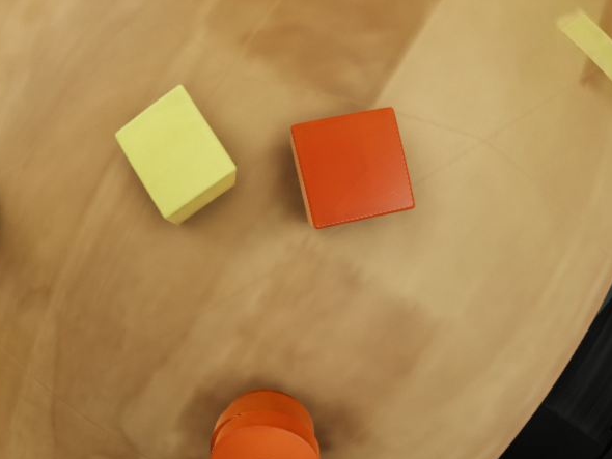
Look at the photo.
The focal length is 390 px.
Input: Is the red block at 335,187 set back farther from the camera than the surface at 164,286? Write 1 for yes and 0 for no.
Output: 0
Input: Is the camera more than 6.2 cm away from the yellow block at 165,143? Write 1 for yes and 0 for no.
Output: 1
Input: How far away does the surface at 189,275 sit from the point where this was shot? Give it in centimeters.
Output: 14.4 cm.
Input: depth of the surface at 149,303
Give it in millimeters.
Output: 145 mm.
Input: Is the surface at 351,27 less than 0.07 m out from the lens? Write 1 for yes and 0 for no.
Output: 0
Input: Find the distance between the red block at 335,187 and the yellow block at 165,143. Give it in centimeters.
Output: 5.4 cm.
